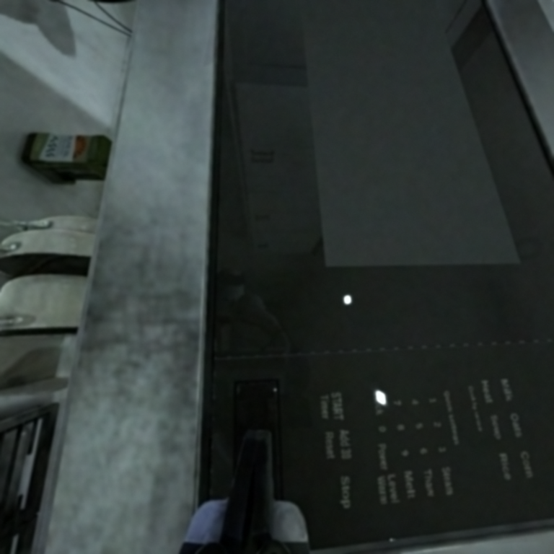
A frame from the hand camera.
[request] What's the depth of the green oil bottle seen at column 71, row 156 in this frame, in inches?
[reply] Estimated at 20.9 in.
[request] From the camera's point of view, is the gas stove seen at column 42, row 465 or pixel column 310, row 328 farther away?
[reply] Farther: the gas stove seen at column 42, row 465
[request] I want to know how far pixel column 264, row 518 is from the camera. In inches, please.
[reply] About 2.7 in from the camera.
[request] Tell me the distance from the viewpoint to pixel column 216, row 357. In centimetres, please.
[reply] That's 13.3 cm.
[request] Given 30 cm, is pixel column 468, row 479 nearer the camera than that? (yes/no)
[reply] Yes.
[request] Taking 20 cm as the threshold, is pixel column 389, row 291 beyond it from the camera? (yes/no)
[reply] No.
